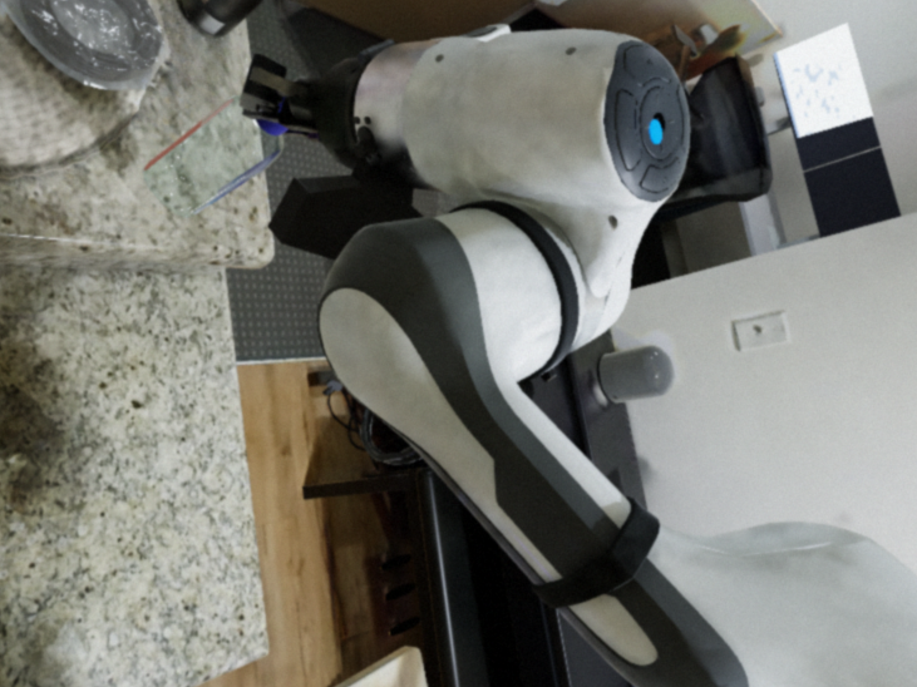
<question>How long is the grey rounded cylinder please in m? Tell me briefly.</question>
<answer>The real-world length of the grey rounded cylinder comes to approximately 0.2m.</answer>
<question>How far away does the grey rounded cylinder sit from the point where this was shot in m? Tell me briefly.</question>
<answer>Measured from the camera, the grey rounded cylinder is 1.6m away.</answer>
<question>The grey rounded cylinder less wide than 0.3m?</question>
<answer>Yes</answer>
